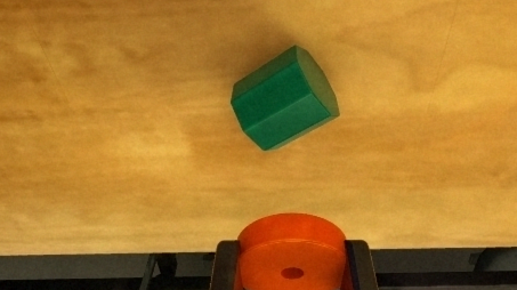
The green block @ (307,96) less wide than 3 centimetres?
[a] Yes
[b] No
[b]

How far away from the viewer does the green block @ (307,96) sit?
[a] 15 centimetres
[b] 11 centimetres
[a]

